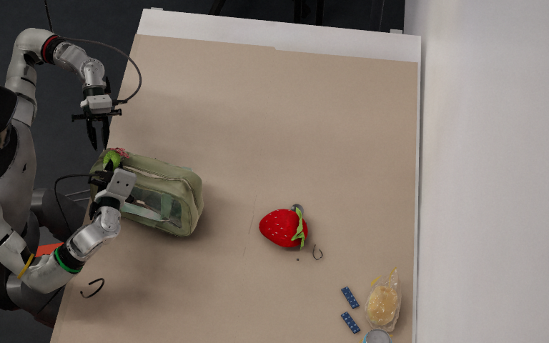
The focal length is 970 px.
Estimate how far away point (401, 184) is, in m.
2.373
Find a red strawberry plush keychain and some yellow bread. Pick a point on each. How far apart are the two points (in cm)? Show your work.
Red strawberry plush keychain: at (284, 221), depth ≈ 224.5 cm
Yellow bread: at (388, 289), depth ≈ 214.4 cm
Offset across the image ≈ 26.9 cm
Depth offset = 224.5 − 214.4 = 10.1 cm
Distance = √(offset across the image² + depth offset²) = √(26.9² + 10.1²) = 28.7 cm
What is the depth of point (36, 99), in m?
3.504
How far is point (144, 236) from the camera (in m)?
2.279
